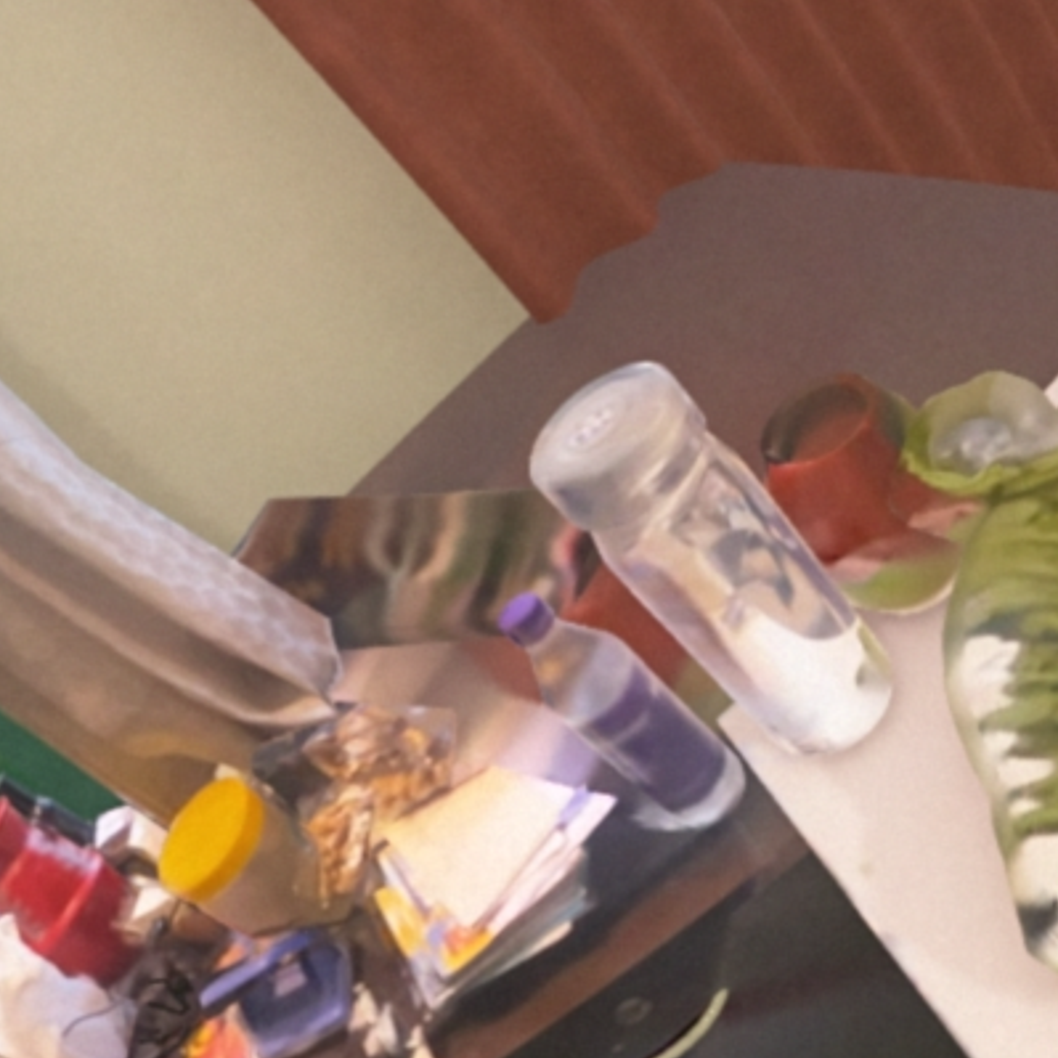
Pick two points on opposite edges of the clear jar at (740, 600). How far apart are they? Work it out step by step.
Actual size ≈ 8.0 cm
Edge pixels: (686, 647), (805, 546)
Apparent size = sqrt((805 - 686)^2 + (647 - 546)^2) = 156 px
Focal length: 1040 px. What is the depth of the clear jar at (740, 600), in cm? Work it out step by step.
Distance = focal length * actual size / apparent size = 1040 * 8.0 / 156 = 53.3 cm
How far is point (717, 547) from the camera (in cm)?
48.5
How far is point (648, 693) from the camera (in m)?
0.585
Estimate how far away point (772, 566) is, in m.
0.504
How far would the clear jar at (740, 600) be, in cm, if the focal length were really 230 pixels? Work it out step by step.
Distance = focal length * actual size / apparent size = 230 * 8.0 / 156 = 11.8 cm
